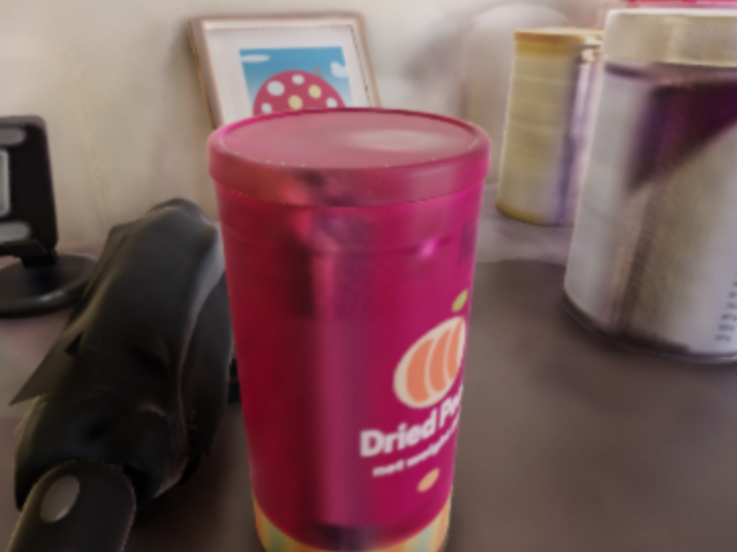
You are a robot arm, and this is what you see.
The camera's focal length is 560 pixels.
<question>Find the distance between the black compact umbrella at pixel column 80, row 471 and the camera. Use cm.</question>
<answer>Roughly 18.2 cm.</answer>
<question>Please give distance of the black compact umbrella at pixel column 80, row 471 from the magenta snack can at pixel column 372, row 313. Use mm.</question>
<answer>Estimated: 116 mm.</answer>
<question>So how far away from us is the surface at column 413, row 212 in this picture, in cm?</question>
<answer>It's about 13.5 cm away.</answer>
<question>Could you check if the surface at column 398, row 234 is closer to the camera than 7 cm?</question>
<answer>no</answer>
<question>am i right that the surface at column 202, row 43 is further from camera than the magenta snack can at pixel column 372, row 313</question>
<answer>yes</answer>
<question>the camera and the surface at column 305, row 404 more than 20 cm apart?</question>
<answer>no</answer>
